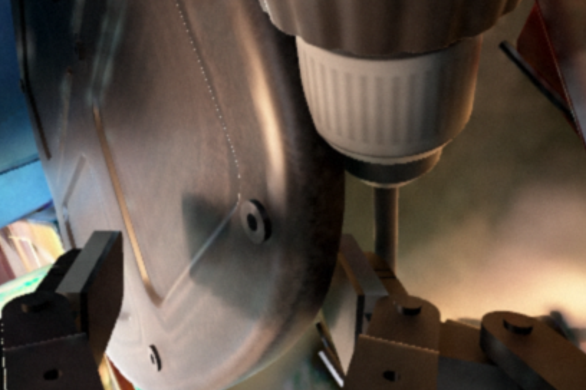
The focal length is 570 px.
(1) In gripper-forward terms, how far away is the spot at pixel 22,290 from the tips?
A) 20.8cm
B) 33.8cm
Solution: A)
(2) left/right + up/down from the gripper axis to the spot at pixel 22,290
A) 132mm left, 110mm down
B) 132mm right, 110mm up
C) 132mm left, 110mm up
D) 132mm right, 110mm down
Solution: A)
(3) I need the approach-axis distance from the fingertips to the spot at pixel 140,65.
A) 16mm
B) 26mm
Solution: B)
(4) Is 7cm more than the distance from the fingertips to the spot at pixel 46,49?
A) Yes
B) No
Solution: B)
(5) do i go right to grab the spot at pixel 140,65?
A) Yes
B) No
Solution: B)
